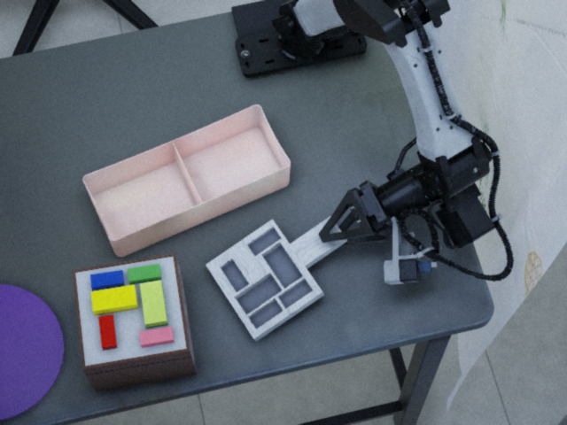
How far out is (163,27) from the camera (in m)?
1.784

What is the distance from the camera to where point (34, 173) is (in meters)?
1.677

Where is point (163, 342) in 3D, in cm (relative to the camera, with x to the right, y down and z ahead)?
(-15.6, 16.8, 144.8)

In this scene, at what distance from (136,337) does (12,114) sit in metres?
0.468

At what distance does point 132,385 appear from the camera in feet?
5.047

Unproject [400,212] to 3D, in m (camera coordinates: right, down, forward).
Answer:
(0.159, -0.001, 1.522)

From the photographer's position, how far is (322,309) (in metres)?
1.582

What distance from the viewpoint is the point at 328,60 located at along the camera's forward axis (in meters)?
1.742

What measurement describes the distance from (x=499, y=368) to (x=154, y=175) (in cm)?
97.8

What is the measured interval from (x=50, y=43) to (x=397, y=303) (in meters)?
1.390

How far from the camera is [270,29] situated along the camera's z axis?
1768 millimetres

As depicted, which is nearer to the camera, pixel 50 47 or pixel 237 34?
pixel 237 34

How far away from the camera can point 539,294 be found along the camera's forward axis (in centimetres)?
237.4

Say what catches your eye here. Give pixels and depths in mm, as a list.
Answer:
- small green block (155,272): 1486 mm
- light green block (151,291): 1469 mm
- small pink block (167,337): 1448 mm
- slotted board (268,281): 1583 mm
- small blue block (105,281): 1481 mm
- chest (128,323): 1465 mm

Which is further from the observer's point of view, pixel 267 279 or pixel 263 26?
pixel 263 26

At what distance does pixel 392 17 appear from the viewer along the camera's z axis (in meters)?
1.319

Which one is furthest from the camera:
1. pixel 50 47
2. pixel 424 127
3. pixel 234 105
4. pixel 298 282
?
pixel 50 47

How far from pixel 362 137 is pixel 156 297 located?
0.432 m
